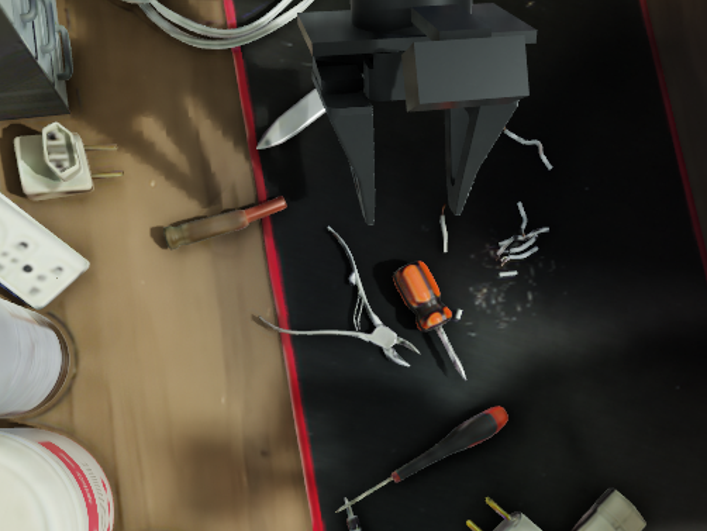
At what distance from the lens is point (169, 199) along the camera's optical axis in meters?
0.519

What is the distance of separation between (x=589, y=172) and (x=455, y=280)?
4.94 inches

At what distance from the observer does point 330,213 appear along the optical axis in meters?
0.526

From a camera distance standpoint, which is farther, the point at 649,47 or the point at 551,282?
the point at 649,47

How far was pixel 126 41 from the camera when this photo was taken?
0.534 m

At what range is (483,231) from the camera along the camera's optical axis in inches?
21.10

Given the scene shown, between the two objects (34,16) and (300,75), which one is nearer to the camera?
(34,16)

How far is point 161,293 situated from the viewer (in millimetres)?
508

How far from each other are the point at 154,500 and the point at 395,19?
1.038ft

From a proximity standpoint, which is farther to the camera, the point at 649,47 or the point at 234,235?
the point at 649,47

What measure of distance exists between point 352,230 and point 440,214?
6.0cm

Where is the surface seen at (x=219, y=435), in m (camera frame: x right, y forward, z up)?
(-0.083, 0.497, -0.106)

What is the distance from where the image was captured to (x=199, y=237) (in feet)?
1.660

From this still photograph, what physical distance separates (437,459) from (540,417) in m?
0.077

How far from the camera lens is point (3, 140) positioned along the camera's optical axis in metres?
0.514

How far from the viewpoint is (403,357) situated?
0.515 meters

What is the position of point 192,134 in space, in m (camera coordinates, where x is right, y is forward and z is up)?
(-0.105, 0.528, 0.085)
